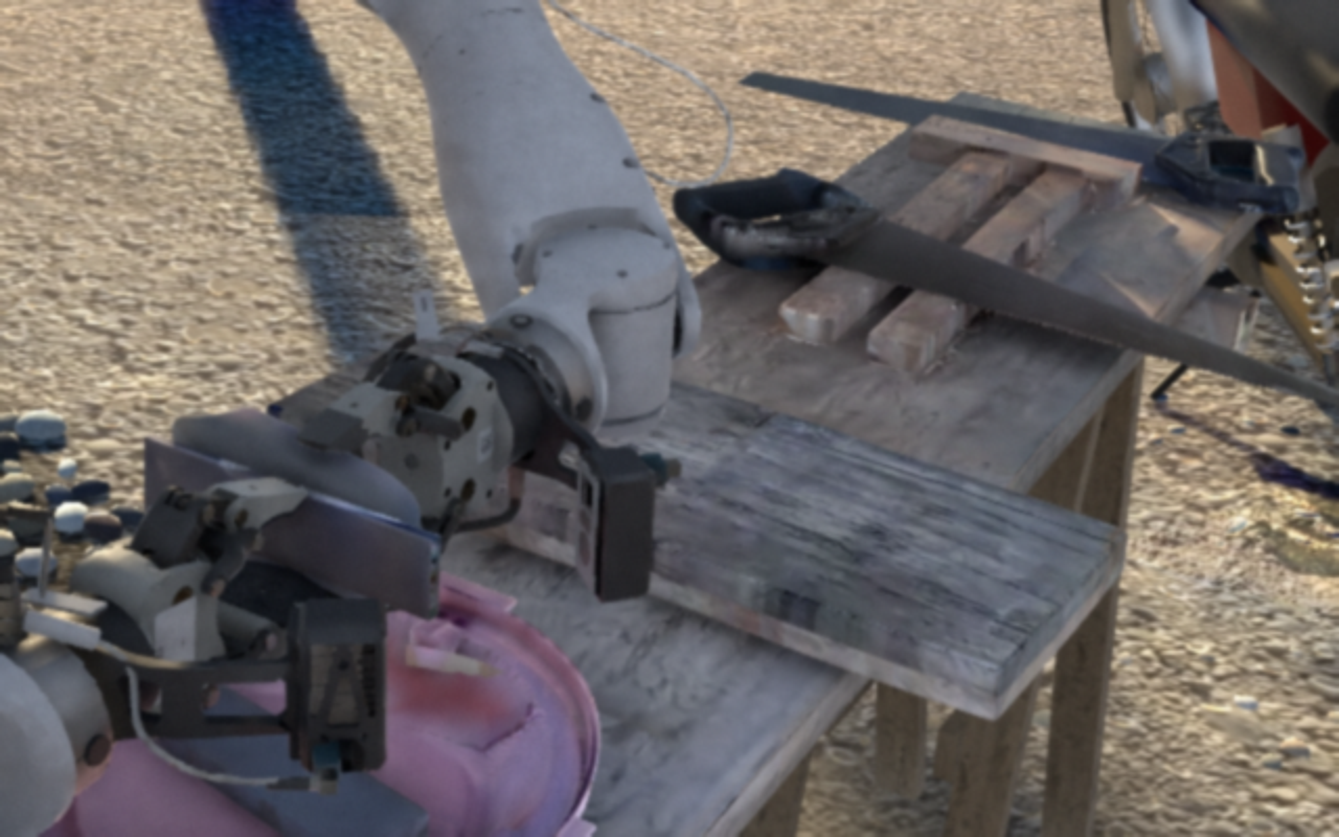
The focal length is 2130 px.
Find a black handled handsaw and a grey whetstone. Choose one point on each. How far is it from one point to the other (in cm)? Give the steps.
Black handled handsaw: pixel (1204, 151), depth ≈ 184.9 cm
Grey whetstone: pixel (254, 442), depth ≈ 95.1 cm
Difference in the image plane ≈ 69.3 cm
Depth difference = 184.9 − 95.1 = 89.8 cm
Distance = √(difference in the image plane² + depth difference²) = √(69.3² + 89.8²) = 113.4 cm
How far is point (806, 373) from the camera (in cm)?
147.4
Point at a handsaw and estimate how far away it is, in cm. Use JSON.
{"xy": [716, 216], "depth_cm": 163.2}
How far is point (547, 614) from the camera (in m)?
1.188
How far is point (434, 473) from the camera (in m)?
1.015
